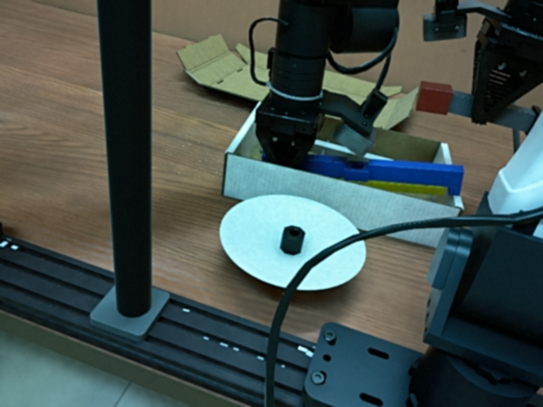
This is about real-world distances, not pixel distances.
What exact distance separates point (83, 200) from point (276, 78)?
9.85 inches

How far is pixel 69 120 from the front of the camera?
2.137 ft

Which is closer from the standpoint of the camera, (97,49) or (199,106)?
(199,106)

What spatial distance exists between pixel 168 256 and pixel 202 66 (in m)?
0.517

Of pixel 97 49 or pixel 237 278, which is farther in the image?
pixel 97 49

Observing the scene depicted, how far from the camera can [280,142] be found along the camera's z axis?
1.690 ft

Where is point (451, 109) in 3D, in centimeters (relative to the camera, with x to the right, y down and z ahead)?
(19.8, -10.3, 50.1)

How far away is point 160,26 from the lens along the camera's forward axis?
105.8 centimetres

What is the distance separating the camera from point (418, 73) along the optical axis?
94.0cm

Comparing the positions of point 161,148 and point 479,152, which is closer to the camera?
point 161,148

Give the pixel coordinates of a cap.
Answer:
(428, 99)

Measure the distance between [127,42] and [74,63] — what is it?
2.247 ft

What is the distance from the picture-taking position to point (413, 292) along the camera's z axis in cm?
46.1

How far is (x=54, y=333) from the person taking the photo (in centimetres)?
36.1

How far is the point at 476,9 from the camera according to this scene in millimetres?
436

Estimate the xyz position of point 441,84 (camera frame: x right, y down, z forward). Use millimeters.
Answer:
(190, -133, 509)

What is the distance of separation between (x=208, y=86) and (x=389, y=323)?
0.519 metres

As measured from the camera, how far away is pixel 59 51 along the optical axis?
0.872 m
